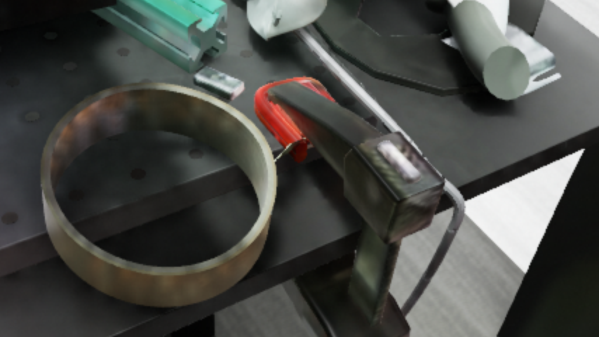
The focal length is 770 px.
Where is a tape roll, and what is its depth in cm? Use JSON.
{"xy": [195, 280], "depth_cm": 26.8}
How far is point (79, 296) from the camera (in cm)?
28.0
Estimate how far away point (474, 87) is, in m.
0.376
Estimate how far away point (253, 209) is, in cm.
31.6
